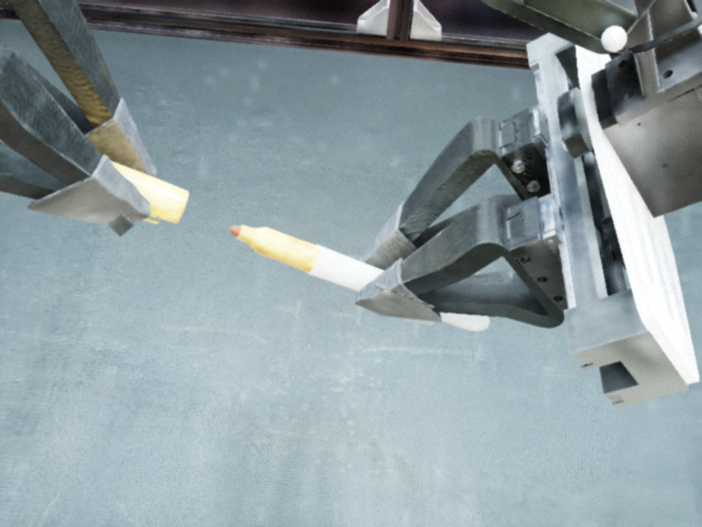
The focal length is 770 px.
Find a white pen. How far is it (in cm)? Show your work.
Pixel: (348, 272)
Opposite edges: (299, 268), (309, 242)
Apparent size = sqrt((309 - 299)**2 + (268 - 242)**2) = 28 px
Real size ~ 1.1 cm
Depth = focal length * real size / apparent size = 770 * 1.1 / 28 = 30.3 cm
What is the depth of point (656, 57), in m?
0.225
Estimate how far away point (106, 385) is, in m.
0.475
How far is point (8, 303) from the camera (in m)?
0.512
